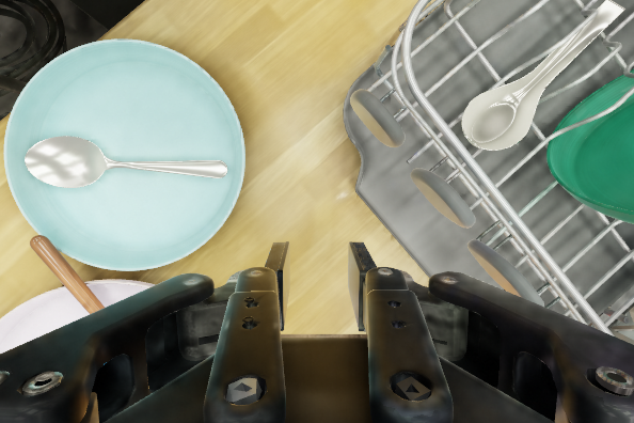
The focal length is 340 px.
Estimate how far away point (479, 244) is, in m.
0.211
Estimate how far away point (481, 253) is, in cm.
20.3
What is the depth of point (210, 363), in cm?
6.7
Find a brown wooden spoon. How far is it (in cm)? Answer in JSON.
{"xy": [76, 284], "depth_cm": 26.5}
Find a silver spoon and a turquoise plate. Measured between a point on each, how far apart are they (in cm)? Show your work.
Silver spoon: pixel (83, 167), depth ≈ 28.9 cm
Turquoise plate: pixel (68, 94), depth ≈ 28.6 cm
Difference in the image plane ≈ 6.2 cm
Depth difference = 28.9 − 28.6 = 0.3 cm
Distance = √(difference in the image plane² + depth difference²) = √(6.2² + 0.3²) = 6.2 cm
